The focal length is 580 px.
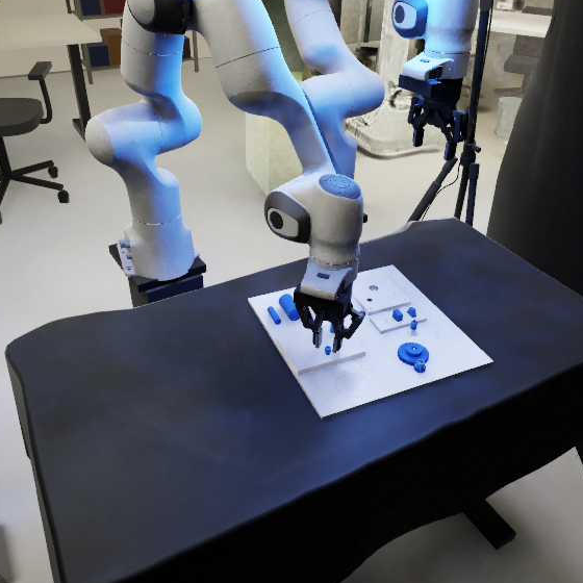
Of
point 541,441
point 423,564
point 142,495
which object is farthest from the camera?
point 423,564

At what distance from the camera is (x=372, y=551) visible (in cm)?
111.8

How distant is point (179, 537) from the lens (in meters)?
0.828

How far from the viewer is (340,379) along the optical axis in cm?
109.4

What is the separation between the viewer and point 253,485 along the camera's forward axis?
905 millimetres

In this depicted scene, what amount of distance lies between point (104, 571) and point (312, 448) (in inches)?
14.19

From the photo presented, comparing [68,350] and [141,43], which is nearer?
[141,43]

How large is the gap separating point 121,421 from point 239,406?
0.678 feet

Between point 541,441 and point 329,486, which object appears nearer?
point 329,486

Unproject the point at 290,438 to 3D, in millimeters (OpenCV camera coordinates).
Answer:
(-1, 252, 984)

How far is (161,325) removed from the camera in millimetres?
1227

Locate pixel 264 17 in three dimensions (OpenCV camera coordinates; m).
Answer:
(-0.041, -0.423, 0.887)

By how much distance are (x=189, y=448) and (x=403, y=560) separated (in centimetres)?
92.4

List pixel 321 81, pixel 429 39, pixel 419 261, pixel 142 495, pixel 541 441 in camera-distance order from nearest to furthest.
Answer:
pixel 142 495 < pixel 429 39 < pixel 541 441 < pixel 321 81 < pixel 419 261

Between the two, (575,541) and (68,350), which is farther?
(575,541)

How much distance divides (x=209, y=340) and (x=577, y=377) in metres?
0.759

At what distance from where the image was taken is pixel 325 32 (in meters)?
1.375

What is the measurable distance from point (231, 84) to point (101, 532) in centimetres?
70.0

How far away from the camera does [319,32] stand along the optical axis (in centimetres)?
137.4

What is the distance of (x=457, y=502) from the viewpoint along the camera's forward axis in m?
1.176

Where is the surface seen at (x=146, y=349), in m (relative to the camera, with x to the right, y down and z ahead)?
(-0.292, 0.116, 1.164)

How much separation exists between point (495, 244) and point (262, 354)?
75.8cm

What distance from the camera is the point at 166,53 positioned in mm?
1034
